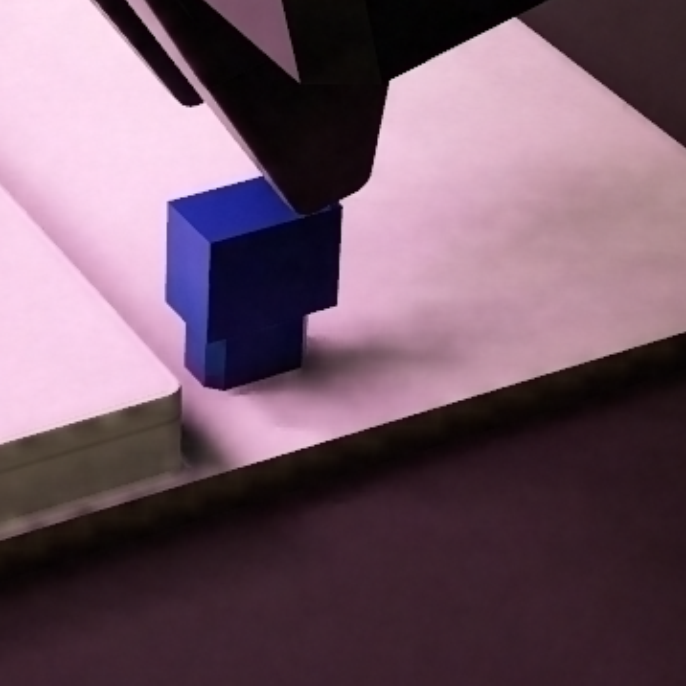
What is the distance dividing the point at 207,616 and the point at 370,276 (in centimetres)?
7.5

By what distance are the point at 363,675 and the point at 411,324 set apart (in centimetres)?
7.0

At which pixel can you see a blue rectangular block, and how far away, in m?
(261, 286), 0.385 m

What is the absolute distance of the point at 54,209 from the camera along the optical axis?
43.2 centimetres

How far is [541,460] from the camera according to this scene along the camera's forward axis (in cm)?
39.7

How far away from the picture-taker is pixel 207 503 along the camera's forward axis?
0.38 meters

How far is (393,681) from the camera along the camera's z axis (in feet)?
1.17

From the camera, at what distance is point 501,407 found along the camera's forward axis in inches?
15.77

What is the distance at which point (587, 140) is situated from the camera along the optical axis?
0.46 m

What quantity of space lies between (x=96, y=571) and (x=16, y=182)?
0.09 meters

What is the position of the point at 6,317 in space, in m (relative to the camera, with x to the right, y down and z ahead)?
(-0.045, -0.004, 0.382)

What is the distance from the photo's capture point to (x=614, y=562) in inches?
14.90

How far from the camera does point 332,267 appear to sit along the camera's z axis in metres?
0.39

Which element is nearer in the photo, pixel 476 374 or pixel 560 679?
pixel 560 679

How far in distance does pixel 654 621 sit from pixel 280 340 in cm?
6.7

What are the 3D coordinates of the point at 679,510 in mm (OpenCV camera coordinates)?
(46, 23, 389)
